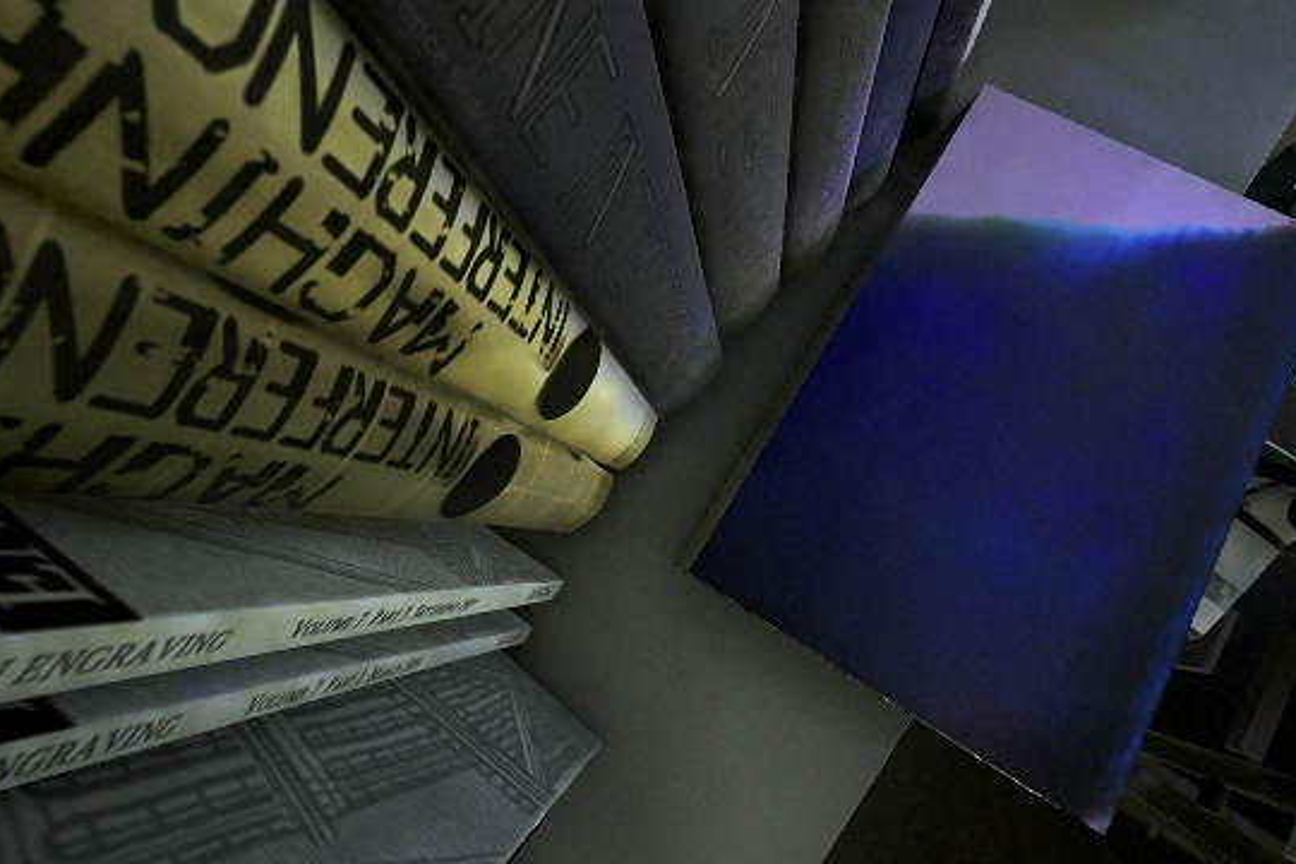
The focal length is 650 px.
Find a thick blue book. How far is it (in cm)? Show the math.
Pixel: (1141, 346)
Edges: (834, 305), (1225, 539)
Apparent span = sqrt((1225 - 834)^2 + (539 - 305)^2) = 456 px
Real span ≈ 14.9 cm
Distance = focal length * real span / apparent span = 650 * 14.9 / 456 = 21.2 cm
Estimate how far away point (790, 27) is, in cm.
13.6
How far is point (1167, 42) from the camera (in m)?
0.31
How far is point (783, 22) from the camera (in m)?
0.13
